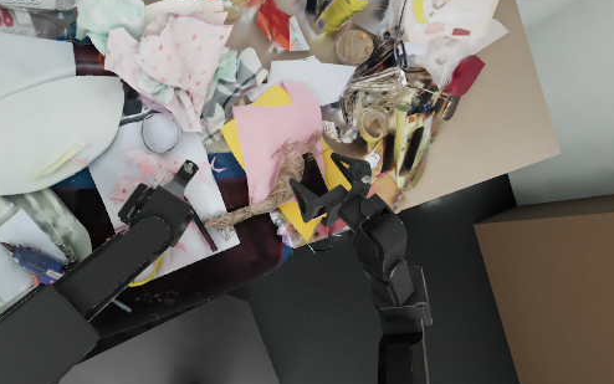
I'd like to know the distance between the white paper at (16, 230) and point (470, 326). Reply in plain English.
Just about 209.6 centimeters.

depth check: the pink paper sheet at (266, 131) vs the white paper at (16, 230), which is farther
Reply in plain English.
the pink paper sheet

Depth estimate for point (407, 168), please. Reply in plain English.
Close to 113.5 centimeters.

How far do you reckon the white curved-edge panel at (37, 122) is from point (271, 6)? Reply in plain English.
Just about 56.5 centimeters.

